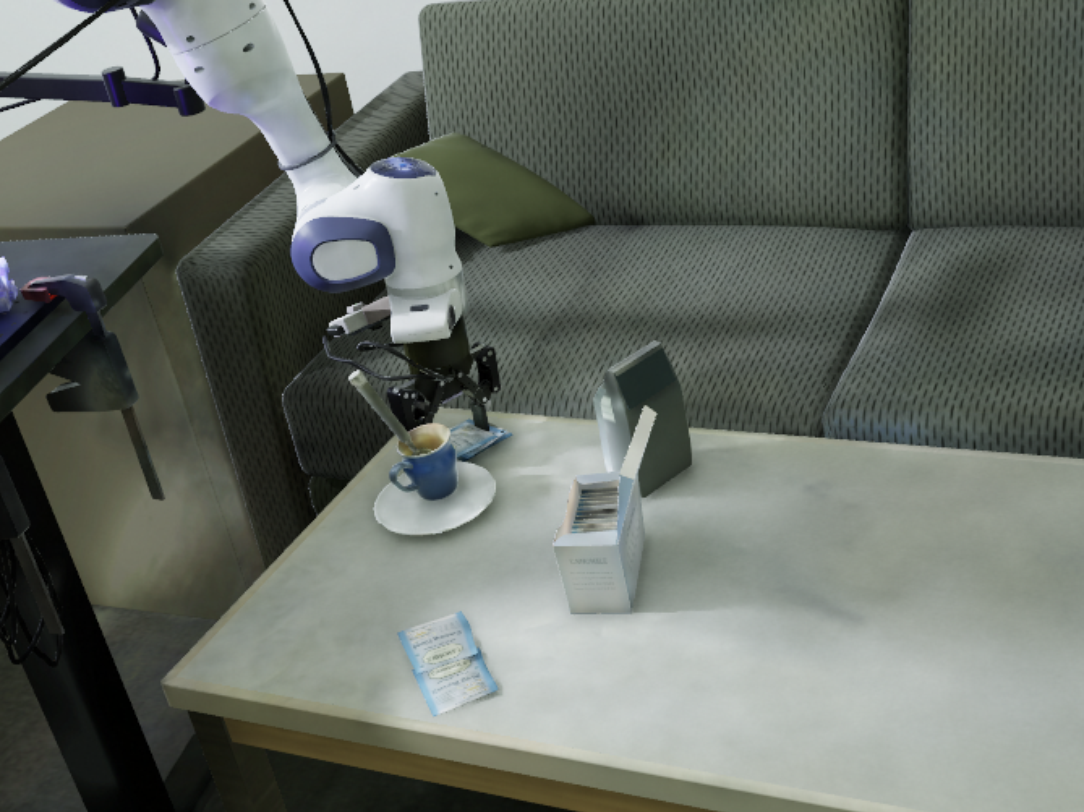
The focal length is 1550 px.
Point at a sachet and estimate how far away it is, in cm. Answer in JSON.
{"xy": [456, 637], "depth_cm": 153.7}
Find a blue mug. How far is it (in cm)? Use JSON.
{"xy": [423, 475], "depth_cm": 172.9}
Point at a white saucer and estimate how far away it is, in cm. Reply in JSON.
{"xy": [418, 519], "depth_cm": 173.3}
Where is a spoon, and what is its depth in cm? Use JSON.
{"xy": [371, 399], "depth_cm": 172.6}
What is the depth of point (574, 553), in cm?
150.2
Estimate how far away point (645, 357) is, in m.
1.650
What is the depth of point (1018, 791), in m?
1.240
